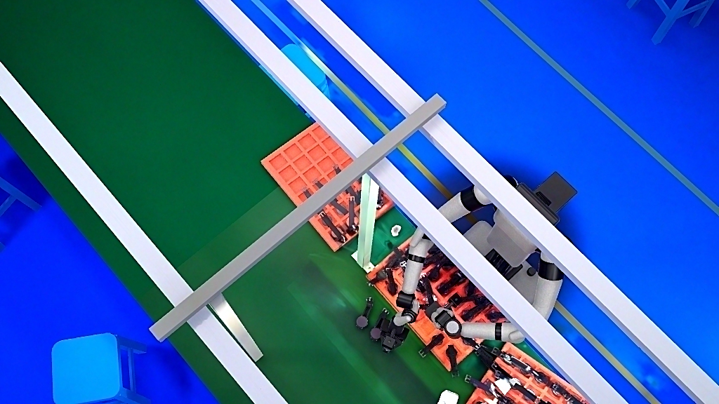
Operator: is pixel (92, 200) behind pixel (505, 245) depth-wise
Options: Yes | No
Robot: No
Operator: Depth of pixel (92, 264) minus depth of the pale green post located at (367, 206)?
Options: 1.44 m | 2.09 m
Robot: 1.44 m
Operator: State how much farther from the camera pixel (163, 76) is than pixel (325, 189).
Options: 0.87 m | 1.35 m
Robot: 1.35 m
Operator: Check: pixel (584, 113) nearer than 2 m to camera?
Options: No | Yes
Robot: No
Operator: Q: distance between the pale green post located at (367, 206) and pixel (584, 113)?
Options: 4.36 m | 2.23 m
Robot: 2.23 m
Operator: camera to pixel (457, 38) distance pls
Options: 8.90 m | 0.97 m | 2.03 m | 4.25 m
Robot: 4.25 m
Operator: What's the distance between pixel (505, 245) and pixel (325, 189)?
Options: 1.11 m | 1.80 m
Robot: 1.11 m
